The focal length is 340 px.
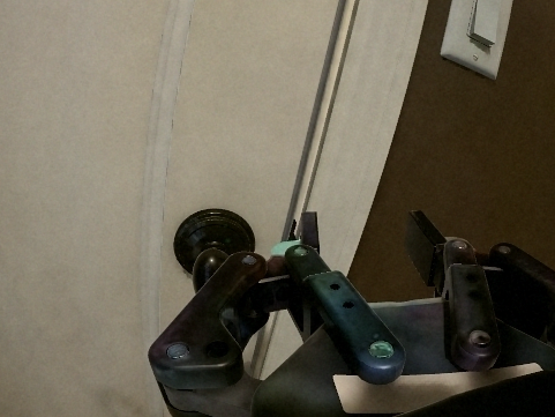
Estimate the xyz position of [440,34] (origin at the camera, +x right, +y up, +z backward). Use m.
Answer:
(0.137, 0.146, -0.239)

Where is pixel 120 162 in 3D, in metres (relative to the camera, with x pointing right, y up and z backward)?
(-0.124, 0.035, -0.249)

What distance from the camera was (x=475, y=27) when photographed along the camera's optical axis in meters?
0.230

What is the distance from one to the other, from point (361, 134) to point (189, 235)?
15.6 centimetres

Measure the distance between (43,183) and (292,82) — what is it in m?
0.221

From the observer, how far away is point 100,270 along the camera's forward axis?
0.287m

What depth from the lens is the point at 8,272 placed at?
0.268 meters

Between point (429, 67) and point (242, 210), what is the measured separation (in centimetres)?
19.8

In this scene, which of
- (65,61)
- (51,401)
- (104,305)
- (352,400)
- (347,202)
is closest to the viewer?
(352,400)

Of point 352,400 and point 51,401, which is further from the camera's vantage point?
point 51,401

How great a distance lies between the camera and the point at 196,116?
23.6cm

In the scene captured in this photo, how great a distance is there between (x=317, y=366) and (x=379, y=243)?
26.1 centimetres

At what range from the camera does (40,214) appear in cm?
25.2

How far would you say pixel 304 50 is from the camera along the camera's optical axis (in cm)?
22.9

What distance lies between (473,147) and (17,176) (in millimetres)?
421

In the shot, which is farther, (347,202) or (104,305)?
(104,305)

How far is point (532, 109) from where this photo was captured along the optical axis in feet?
0.950

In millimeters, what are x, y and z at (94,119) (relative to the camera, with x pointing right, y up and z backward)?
(-141, 66, -230)

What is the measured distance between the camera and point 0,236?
0.252 metres

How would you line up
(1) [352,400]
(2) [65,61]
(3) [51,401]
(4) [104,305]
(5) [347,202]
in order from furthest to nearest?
(3) [51,401]
(4) [104,305]
(5) [347,202]
(2) [65,61]
(1) [352,400]

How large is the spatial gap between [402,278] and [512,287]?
24.2 centimetres

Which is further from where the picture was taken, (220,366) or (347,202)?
(347,202)

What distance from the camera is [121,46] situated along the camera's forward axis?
21.2 cm
